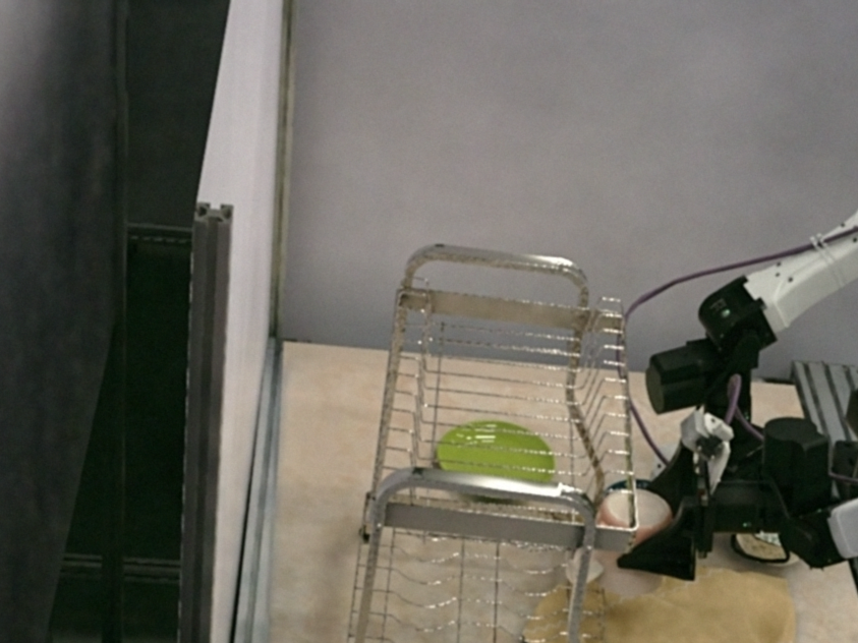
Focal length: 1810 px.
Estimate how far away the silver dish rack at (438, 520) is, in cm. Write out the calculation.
Real size ≈ 25.2 cm
Edges: (363, 509), (632, 545)
Size in the image = √((632 - 363)² + (545 - 509)²) = 271 px
Distance from the camera = focal length × real size / size in the image = 1810 × 25.2 / 271 = 168.3 cm
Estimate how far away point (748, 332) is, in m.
2.066
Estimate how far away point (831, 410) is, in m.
2.519
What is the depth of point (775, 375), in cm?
262.7
